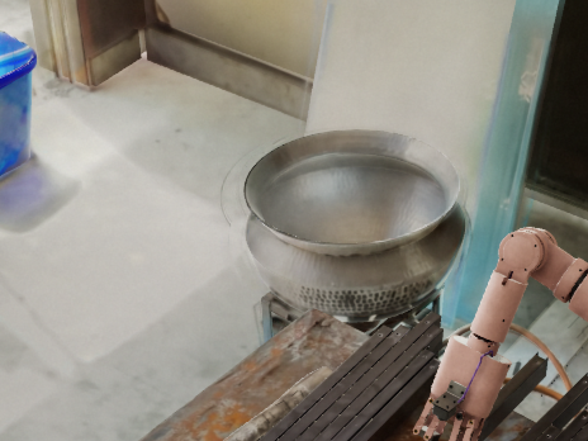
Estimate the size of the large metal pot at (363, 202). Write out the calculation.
Real size ≈ 43.7 cm
Edge pixels: (245, 225), (465, 225)
Size in pixels = 465 − 245 = 220 px
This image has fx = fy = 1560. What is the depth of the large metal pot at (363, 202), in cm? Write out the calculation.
Distance from the camera = focal length × real size / size in pixels = 1560 × 43.7 / 220 = 309.9 cm
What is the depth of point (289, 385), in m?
2.286
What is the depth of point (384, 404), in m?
2.211
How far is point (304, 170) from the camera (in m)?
3.304
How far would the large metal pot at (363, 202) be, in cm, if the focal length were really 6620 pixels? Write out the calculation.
Distance from the camera = focal length × real size / size in pixels = 6620 × 43.7 / 220 = 1315.0 cm
